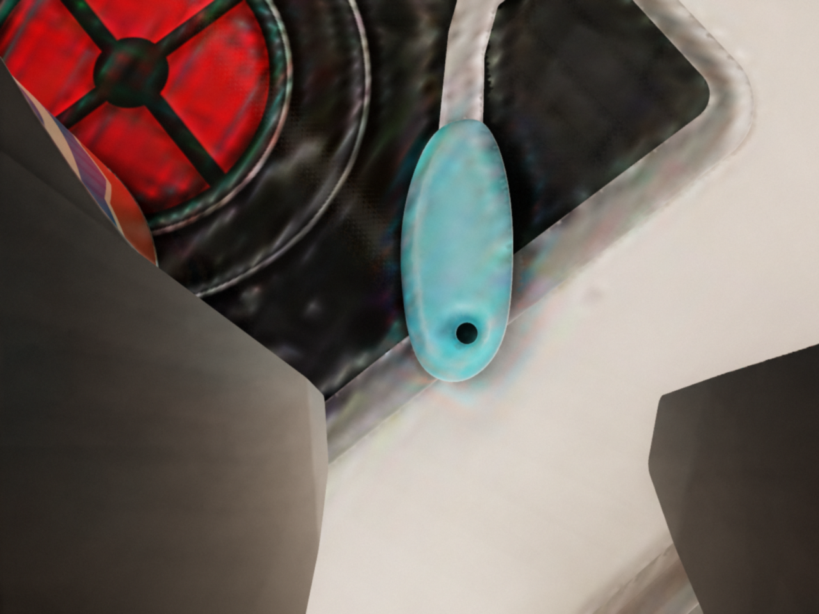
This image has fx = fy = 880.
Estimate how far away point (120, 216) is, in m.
0.15
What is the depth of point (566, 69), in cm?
17.0
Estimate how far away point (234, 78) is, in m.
0.17
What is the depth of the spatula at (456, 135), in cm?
16.3
